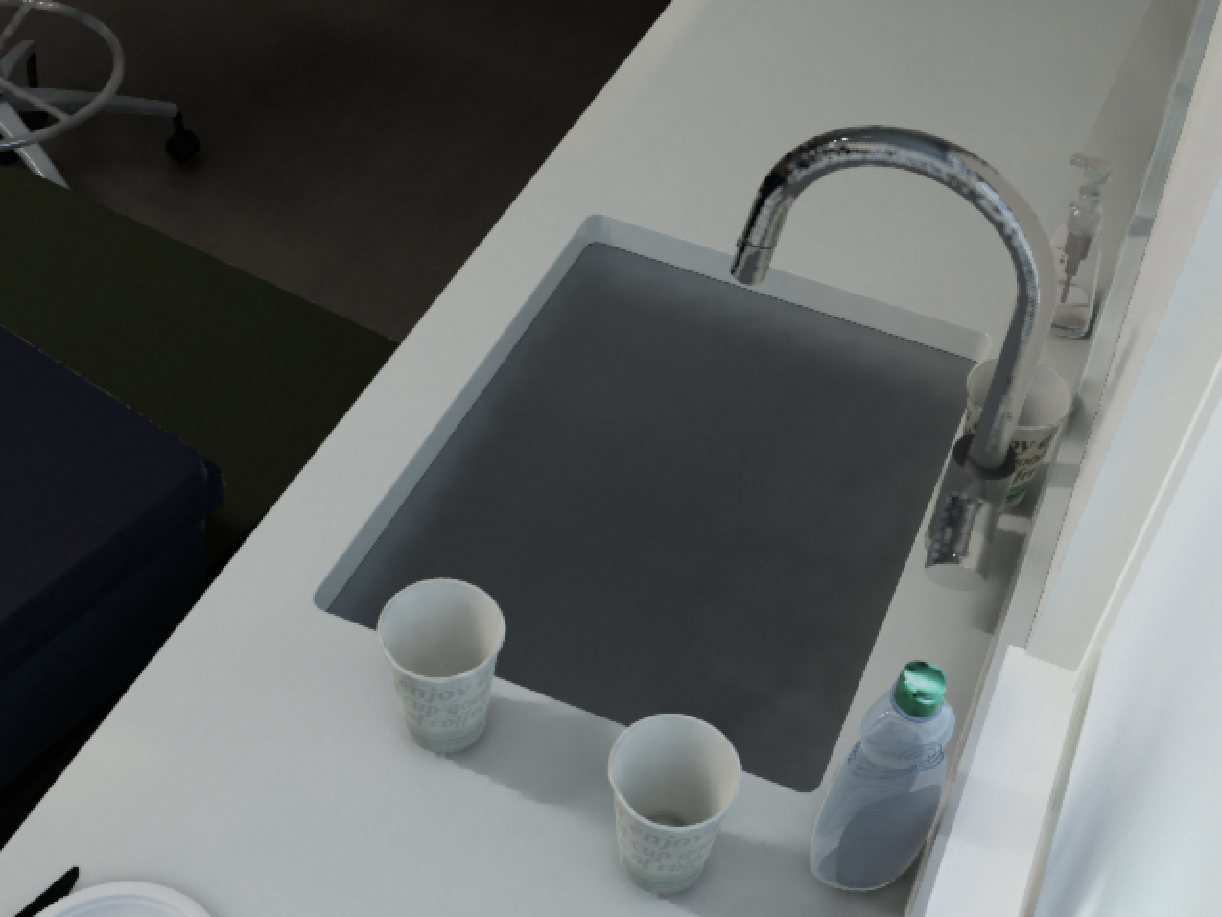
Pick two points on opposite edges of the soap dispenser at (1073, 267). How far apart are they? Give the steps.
Physical size: about 17.8 cm
Edge pixels: (1064, 335), (1088, 157)
Size in pixels = sqrt((1088 - 1064)^2 + (335 - 157)^2) = 180 px
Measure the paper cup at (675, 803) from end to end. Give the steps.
Physical size: about 12.7 cm
Edge pixels: (675, 714), (675, 891)
Size in pixels = 891 - 714 = 177 px
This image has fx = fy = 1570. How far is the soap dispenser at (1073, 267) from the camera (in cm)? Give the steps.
Depth = focal length * physical size / size in pixels = 1570 * 17.8 / 180 = 155.3 cm
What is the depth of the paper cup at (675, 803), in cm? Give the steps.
Depth = focal length * physical size / size in pixels = 1570 * 12.7 / 177 = 112.6 cm
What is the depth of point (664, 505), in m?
1.39
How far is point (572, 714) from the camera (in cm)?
118.7
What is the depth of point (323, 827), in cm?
110.7
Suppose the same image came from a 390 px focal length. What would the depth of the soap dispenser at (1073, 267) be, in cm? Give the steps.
Depth = focal length * physical size / size in pixels = 390 * 17.8 / 180 = 38.6 cm
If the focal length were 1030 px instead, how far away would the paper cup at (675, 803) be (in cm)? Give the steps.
Depth = focal length * physical size / size in pixels = 1030 * 12.7 / 177 = 73.9 cm
